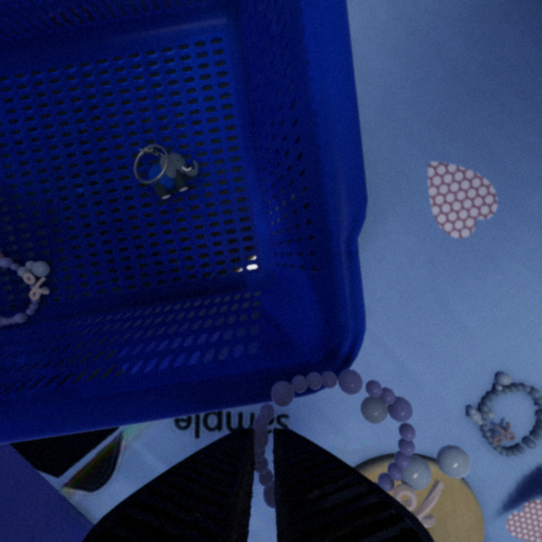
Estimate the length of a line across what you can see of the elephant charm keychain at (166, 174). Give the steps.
Real span ≈ 4.3 cm
Opposite edges: (134, 161), (187, 183)
Apparent span = √((187 - 134)² + (183 - 161)²) = 57 px
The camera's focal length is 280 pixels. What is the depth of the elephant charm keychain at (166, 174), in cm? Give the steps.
Depth = focal length × real span / apparent span = 280 × 4.3 / 57 = 21.1 cm
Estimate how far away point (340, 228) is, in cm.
10.6
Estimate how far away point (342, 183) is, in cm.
10.4
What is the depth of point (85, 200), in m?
0.207
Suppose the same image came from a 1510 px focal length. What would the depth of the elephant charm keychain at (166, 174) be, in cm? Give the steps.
Depth = focal length × real span / apparent span = 1510 × 4.3 / 57 = 113.9 cm
